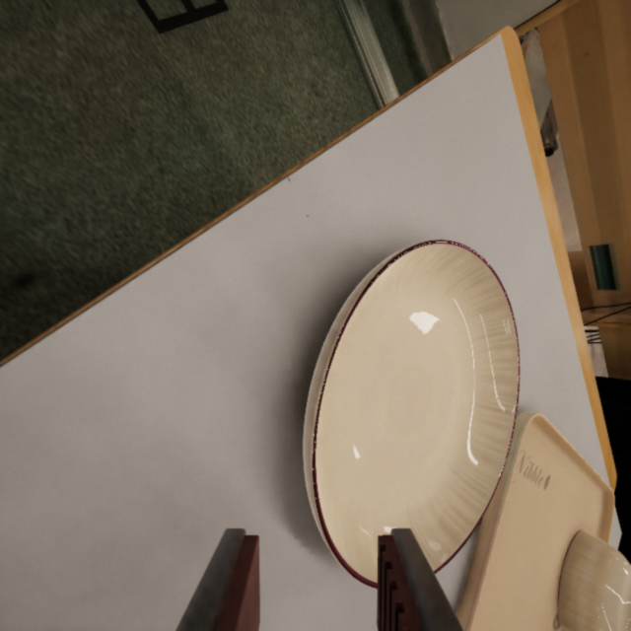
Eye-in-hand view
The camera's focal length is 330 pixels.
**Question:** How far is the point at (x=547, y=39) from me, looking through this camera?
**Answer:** 1001 millimeters.

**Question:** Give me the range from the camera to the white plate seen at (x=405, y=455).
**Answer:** 195 millimeters.

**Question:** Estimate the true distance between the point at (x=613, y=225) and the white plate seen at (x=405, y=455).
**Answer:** 1499 millimeters.

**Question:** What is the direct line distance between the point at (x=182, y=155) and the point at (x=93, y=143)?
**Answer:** 162 millimeters.

